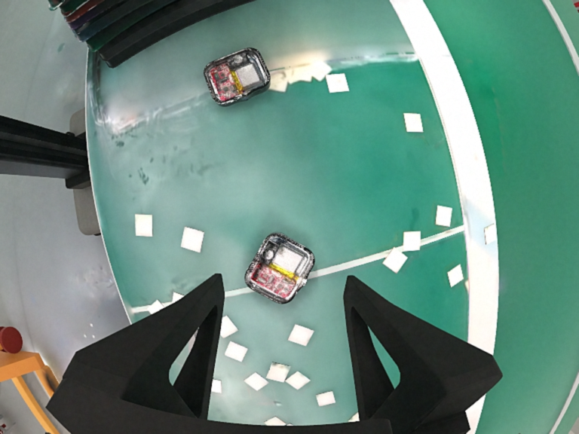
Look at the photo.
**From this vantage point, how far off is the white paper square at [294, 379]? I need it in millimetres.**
Estimated at 187 millimeters.

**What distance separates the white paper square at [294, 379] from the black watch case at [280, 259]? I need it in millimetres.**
Around 108 millimeters.

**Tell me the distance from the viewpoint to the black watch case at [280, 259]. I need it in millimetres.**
I'd estimate 176 millimeters.

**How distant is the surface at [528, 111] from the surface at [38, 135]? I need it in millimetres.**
Looks like 907 millimeters.

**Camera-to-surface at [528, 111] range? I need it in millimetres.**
Roughly 183 millimeters.

